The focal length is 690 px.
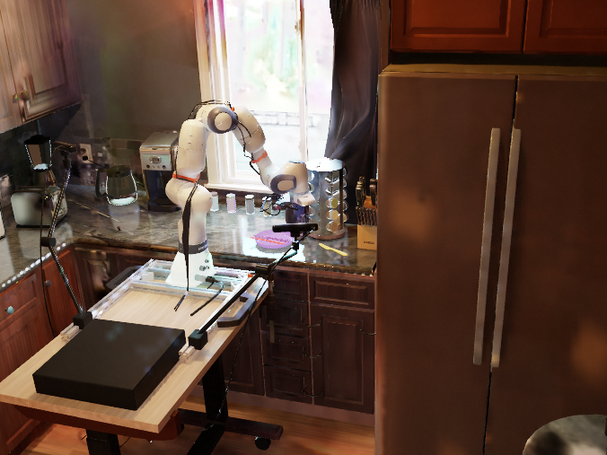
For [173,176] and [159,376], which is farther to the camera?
[173,176]

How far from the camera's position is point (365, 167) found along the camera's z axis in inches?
128.77

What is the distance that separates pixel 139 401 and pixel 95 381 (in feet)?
0.486

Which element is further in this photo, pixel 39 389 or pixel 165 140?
pixel 165 140

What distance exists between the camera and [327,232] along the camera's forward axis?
3174 millimetres

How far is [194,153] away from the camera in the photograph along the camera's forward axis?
267.7 centimetres

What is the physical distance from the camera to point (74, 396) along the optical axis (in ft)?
7.077

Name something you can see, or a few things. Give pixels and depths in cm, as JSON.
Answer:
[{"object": "glass container", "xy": [119, 192], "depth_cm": 364.8}]

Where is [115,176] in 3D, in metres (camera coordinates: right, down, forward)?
(-0.982, -0.267, 3.625)

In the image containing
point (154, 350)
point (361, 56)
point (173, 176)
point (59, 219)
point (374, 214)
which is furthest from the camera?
point (59, 219)

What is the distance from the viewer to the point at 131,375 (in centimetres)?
214.5

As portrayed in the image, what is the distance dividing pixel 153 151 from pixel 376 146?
1.112 meters

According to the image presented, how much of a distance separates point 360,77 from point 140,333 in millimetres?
1567

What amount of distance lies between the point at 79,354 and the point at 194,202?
0.724 metres

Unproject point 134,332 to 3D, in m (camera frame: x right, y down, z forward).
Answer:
(-0.583, 0.362, 2.384)

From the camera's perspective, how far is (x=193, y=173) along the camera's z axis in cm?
272.9

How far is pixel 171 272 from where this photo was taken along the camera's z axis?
2.791m

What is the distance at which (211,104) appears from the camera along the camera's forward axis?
2698 millimetres
